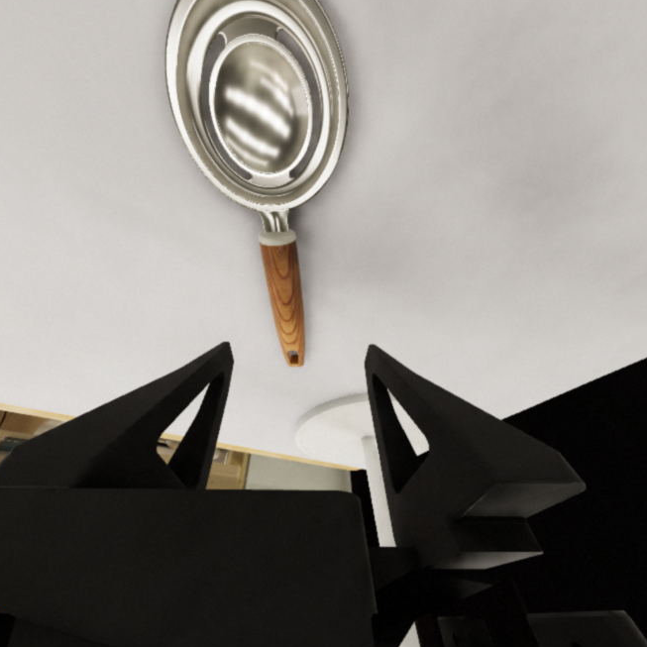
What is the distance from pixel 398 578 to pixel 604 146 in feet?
0.692

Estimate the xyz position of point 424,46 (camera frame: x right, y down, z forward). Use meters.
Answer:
(0.039, -0.109, 0.108)

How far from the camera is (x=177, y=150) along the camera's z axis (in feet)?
0.388

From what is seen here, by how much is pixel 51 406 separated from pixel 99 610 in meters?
0.385

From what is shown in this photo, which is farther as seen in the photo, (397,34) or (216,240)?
(216,240)

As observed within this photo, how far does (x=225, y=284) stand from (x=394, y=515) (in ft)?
0.535

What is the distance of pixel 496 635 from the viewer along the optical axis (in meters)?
0.928

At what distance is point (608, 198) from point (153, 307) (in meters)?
0.301

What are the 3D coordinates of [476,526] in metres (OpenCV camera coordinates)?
(0.036, 0.050, 0.053)

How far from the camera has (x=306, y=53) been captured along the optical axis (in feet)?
0.317

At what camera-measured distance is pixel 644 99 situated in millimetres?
127

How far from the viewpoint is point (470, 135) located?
127 mm

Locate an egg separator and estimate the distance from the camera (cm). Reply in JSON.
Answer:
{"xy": [251, 102], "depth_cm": 11.0}

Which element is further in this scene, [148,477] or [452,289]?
[452,289]

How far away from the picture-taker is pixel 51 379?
21.8 cm

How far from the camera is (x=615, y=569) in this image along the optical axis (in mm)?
798

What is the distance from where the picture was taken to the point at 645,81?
0.123m

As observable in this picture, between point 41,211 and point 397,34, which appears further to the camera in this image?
point 41,211
